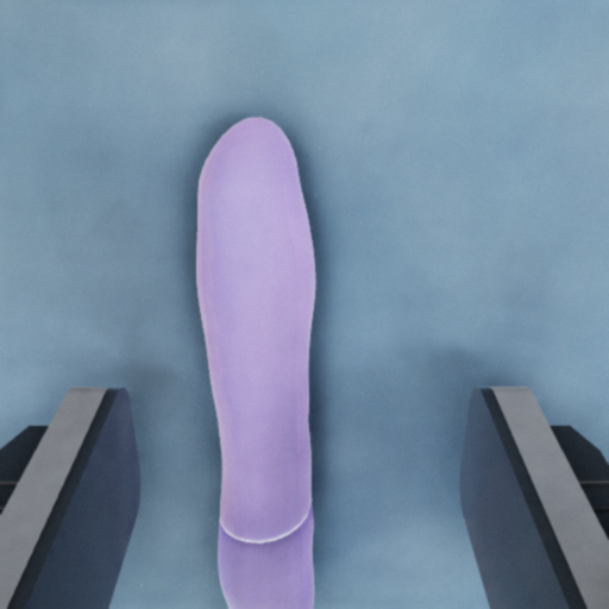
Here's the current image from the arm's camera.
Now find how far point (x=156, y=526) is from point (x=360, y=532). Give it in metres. 0.036 metres
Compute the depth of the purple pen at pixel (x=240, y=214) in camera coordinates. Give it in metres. 0.081 metres
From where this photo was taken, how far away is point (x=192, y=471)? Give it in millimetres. 117 millimetres
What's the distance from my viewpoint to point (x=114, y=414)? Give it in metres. 0.090 metres
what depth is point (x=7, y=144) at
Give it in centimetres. 9.0 centimetres
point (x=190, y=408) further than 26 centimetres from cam no
